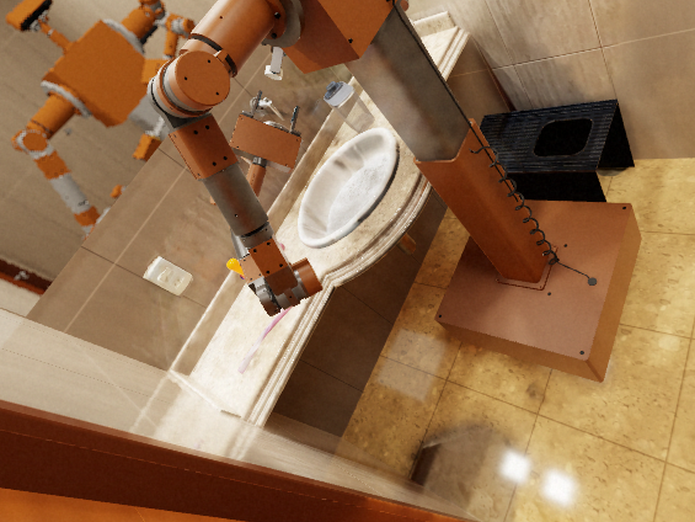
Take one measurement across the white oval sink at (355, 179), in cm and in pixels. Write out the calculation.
True span ≈ 44.7 cm
Opposite edges: (298, 237), (397, 139)
Apparent span = √((397 − 298)² + (237 − 139)²) = 139 px
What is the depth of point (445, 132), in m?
1.017
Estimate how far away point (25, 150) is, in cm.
102.3
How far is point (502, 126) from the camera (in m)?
1.837
